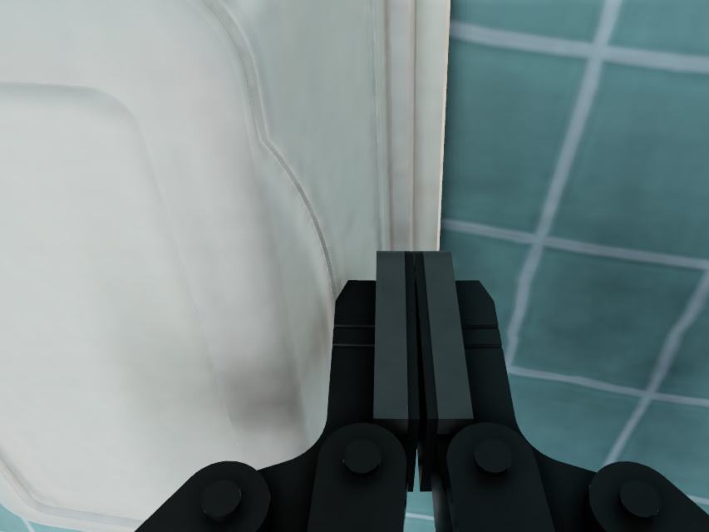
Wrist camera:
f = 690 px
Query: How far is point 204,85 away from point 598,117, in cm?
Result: 8.5 cm
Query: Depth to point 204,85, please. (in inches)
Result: 3.0 in
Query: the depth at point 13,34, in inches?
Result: 3.0 in
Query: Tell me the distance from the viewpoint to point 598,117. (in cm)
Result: 13.2 cm
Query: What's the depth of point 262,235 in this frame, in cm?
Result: 9.3 cm
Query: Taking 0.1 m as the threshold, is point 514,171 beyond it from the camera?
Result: Yes
